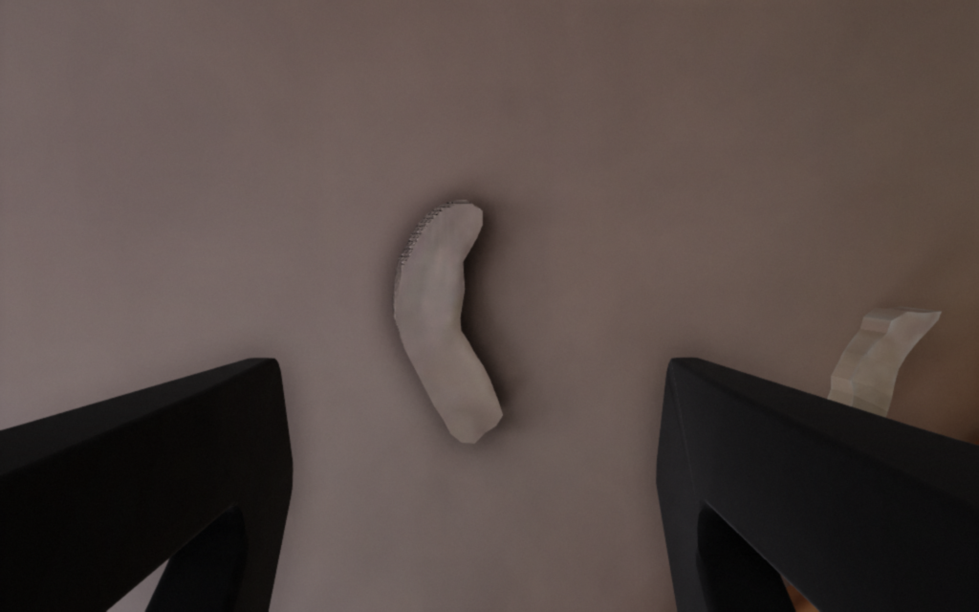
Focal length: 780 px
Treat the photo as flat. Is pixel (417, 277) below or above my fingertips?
above
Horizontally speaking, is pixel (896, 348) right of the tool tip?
yes
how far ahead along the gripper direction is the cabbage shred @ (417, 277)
about 2.2 cm
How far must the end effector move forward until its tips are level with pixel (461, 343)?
about 2.1 cm
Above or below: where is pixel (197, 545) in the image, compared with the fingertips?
below
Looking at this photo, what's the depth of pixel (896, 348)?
about 9.2 cm
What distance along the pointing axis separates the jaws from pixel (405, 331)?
about 2.1 cm
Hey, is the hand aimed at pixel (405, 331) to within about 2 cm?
yes
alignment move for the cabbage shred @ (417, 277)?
0.7 cm to the left / 0.5 cm up
